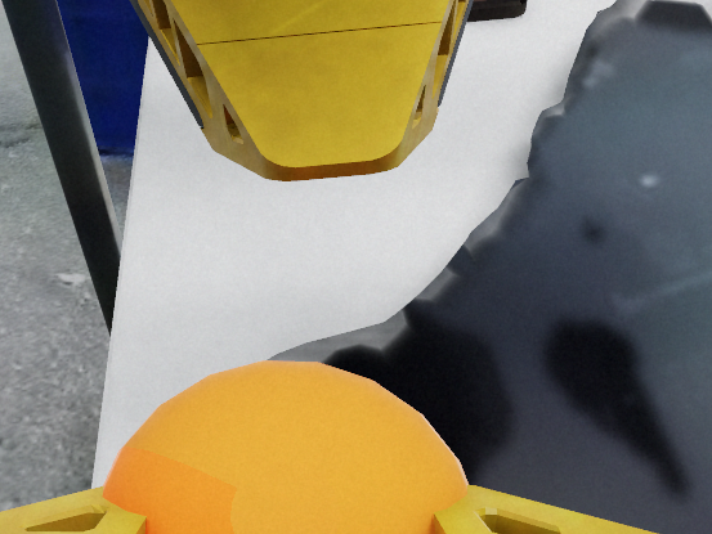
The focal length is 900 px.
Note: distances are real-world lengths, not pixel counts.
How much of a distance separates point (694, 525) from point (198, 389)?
19.5cm

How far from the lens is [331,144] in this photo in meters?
0.102

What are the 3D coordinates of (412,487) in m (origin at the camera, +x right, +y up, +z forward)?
(0.004, -0.017, 0.070)

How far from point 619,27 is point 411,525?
0.397 meters

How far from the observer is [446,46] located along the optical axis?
5.06 inches

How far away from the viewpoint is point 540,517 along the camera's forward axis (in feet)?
0.226

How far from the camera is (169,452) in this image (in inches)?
2.76

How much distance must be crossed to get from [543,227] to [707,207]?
0.056 meters

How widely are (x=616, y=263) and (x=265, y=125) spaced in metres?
0.228

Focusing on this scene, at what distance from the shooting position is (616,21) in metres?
0.433

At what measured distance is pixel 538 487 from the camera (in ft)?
0.776

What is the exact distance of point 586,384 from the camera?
0.273m

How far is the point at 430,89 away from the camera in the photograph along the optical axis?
119 millimetres

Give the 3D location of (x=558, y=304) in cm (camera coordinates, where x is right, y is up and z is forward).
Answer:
(6.4, -1.2, 29.4)

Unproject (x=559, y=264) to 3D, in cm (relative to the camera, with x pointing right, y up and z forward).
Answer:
(6.8, 0.0, 31.1)

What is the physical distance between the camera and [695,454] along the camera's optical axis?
0.248 metres
